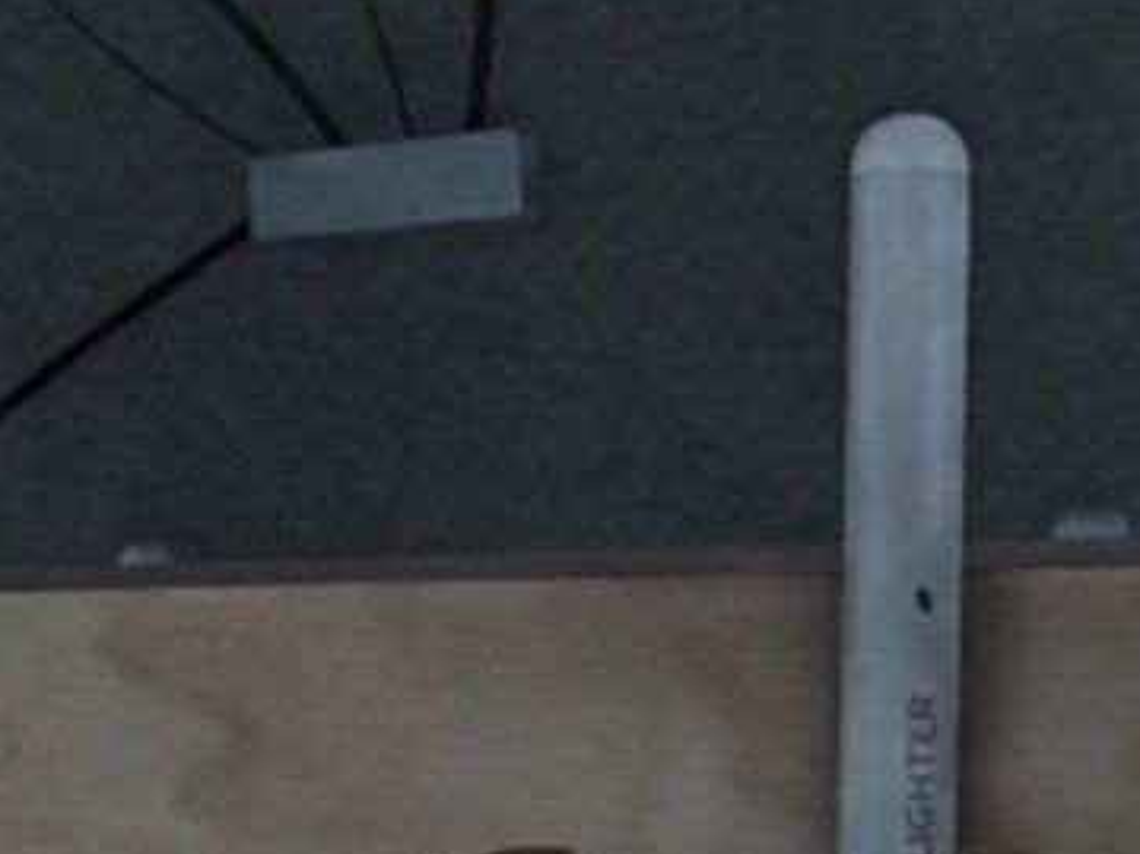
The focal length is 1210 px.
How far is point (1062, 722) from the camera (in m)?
0.13
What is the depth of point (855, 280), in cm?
12.5
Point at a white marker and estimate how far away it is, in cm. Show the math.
Position in the image: (884, 246)
Opposite edges: (842, 681), (958, 683)
Size in the image = √((958 − 842)² + (683 − 681)²) = 116 px
Real size ≈ 1.2 cm
Depth = focal length × real size / size in the image = 1210 × 1.2 / 116 = 12.5 cm
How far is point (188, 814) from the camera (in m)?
0.16
